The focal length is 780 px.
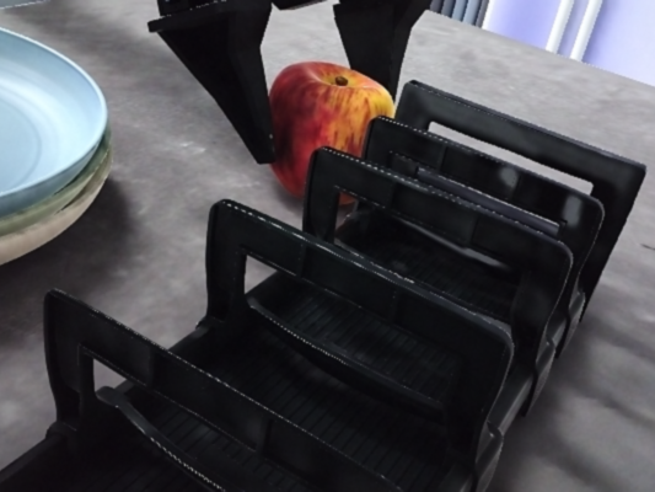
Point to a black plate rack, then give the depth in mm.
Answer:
(392, 316), 228 mm

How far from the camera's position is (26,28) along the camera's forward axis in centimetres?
56.4

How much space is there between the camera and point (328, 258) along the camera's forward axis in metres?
0.24

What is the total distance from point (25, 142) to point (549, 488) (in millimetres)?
274

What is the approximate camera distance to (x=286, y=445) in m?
0.18

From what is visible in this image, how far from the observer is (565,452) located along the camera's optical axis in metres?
0.29

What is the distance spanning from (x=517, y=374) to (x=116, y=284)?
0.17 metres

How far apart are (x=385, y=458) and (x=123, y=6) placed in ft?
1.67

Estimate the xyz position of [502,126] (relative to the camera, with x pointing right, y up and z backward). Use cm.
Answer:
(8.0, 5.5, -35.3)

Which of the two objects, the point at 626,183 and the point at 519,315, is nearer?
the point at 519,315

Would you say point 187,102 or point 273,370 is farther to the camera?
point 187,102

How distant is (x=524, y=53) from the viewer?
74.0 cm

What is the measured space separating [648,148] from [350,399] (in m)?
0.40

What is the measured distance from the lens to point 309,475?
0.17m

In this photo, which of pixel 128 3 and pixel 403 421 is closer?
pixel 403 421

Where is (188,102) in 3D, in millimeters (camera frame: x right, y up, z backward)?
(-90, 93, -503)

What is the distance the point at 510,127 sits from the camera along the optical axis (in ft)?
1.15

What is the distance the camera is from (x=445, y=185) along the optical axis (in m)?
0.38
